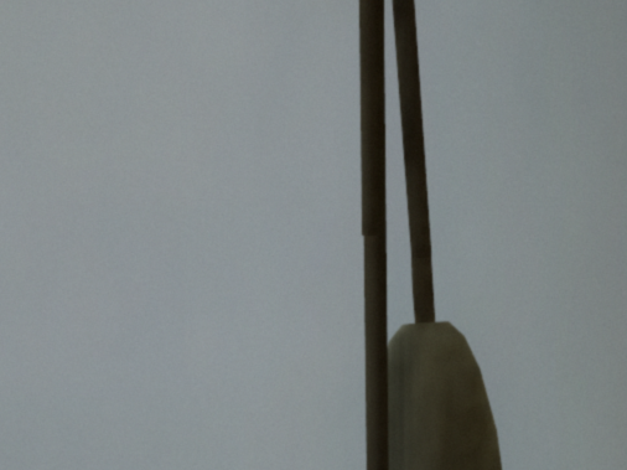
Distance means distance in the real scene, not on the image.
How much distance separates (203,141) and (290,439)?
0.093ft

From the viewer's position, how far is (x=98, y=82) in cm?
11.4

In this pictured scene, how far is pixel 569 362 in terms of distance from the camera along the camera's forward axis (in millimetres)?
132

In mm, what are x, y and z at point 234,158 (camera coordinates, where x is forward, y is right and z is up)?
(118, -7, 7)

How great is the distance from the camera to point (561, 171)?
0.423 ft

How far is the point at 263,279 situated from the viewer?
4.74 inches

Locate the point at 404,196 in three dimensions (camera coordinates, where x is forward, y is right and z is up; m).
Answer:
(0.124, 0.008, 0.004)

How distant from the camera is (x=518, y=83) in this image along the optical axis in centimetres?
12.6

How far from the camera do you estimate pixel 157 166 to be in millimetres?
116

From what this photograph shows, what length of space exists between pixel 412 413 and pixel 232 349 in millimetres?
30

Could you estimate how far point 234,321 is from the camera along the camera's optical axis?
12.0cm

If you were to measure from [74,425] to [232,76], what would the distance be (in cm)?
3.3

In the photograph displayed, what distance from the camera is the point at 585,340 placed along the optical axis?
132mm

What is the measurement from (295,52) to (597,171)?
0.107 ft

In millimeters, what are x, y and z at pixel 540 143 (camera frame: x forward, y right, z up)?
(128, 22, 9)

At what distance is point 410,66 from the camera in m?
0.094
